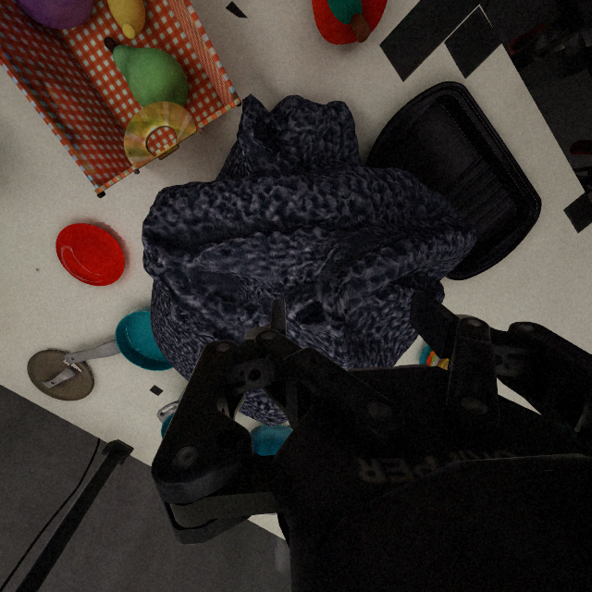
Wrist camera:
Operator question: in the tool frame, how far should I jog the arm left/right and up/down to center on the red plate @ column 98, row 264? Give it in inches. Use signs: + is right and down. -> [-12.5, 2.2]
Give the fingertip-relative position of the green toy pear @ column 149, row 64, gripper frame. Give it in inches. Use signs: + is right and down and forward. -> [-6.7, -6.9, 8.4]
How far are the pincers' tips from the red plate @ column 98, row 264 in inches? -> 16.6
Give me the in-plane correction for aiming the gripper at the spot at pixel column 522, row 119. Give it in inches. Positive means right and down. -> [11.0, -5.3]
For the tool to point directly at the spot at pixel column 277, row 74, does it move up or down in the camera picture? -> up
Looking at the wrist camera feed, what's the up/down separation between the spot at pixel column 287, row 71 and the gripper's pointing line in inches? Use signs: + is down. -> -7.3
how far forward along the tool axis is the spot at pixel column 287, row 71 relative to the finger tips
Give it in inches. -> 10.7
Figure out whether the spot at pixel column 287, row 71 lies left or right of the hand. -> left
